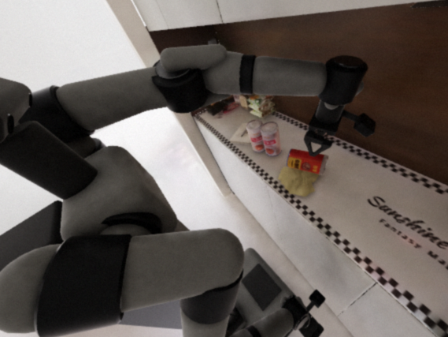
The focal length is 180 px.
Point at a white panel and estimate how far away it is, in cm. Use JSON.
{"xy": [292, 227], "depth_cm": 69.5}
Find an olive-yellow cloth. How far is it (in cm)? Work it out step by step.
Position in the image: (292, 181)
Edge pixels: (277, 177), (312, 185)
Span in pixels = sqrt((312 - 277)**2 + (185 - 177)**2) = 36 px
Actual span ~ 11.9 cm
Distance = focal length * actual span / span in pixels = 180 * 11.9 / 36 = 59.5 cm
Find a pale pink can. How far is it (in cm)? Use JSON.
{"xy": [272, 147], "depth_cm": 68.9}
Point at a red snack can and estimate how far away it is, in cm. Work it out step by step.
Position in the image: (298, 156)
Edge pixels: (287, 156), (321, 164)
Span in pixels = sqrt((321 - 287)**2 + (164 - 156)**2) = 35 px
Actual span ~ 10.6 cm
Distance = focal length * actual span / span in pixels = 180 * 10.6 / 35 = 54.5 cm
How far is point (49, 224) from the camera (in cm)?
26.9
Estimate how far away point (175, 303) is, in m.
0.500
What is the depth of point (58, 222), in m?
0.274
